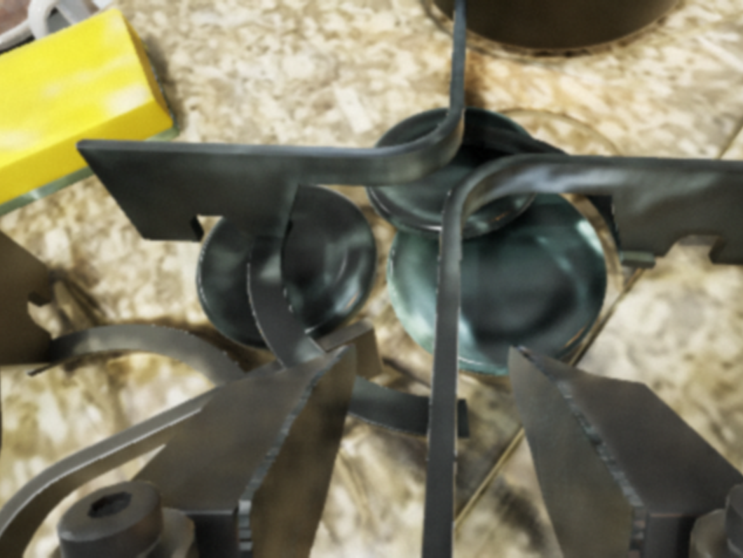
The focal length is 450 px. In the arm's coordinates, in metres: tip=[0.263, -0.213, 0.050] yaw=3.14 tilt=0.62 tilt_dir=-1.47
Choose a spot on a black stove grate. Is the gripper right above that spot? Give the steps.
Black stove grate: at (204, 173)
Where the gripper would land: (433, 364)
Gap right in the picture ≈ -0.071 m
Gap up in the picture ≈ 0.063 m
Picture right, in the arm's axes = (cos(yaw), sin(yaw)) = (cos(3.14), sin(3.14)) = (-1.000, 0.002)
Picture up, in the arm's axes = (-sin(yaw), cos(yaw)) = (-0.002, -1.000)
Move = gap right · picture right + gap up · picture up = -0.071 · (-1.000, 0.002) + 0.063 · (-0.002, -1.000) = (0.071, -0.063) m
Goal = tip + move = (0.263, -0.213) + (0.071, -0.063) = (0.334, -0.276) m
Distance to move = √(0.071² + (-0.063)²) = 0.095 m
Lined up (within 0.02 m)? 0.095 ≥ 0.02, so no
